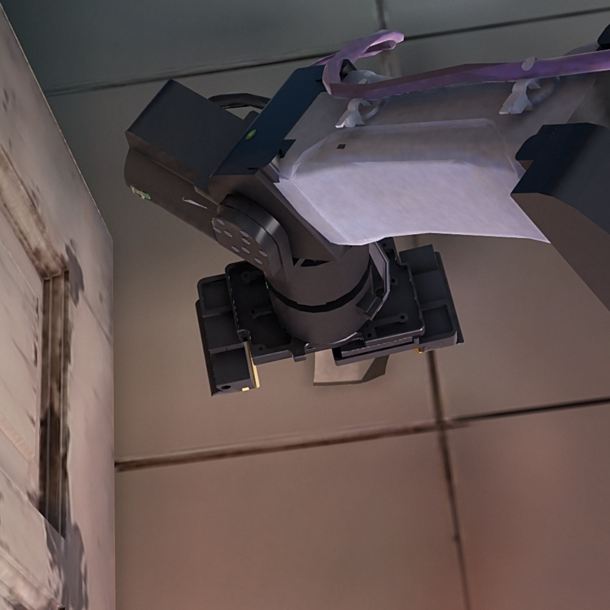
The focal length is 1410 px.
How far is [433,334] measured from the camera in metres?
0.79

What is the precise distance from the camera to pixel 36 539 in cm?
77.5

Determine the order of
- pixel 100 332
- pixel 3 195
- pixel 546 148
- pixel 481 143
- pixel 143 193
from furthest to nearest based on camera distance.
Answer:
pixel 100 332
pixel 3 195
pixel 143 193
pixel 481 143
pixel 546 148

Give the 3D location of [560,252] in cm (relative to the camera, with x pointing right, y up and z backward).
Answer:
(8.1, 1.7, -44.9)

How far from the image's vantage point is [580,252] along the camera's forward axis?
0.44 meters

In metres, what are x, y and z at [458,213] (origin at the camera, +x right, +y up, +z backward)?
(0.057, 0.034, -0.529)

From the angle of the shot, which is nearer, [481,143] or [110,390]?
[481,143]

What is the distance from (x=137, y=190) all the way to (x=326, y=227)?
0.16 metres

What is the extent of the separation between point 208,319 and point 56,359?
13.0 cm

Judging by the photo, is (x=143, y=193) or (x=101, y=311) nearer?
(x=143, y=193)

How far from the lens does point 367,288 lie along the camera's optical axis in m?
0.75

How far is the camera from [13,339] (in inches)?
31.39

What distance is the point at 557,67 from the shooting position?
0.46m

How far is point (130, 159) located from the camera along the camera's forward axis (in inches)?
28.27

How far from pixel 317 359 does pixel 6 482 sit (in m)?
0.34

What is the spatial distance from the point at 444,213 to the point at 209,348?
0.29m

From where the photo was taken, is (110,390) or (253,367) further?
(110,390)

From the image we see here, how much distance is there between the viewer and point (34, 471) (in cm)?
83.4

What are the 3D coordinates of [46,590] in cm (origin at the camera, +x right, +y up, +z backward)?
(-14.4, -15.9, -78.6)

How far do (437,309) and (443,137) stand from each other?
30.0 cm

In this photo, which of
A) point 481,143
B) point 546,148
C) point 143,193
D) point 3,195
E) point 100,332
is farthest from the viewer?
point 100,332

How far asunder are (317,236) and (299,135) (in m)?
0.05

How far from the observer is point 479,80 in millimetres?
491
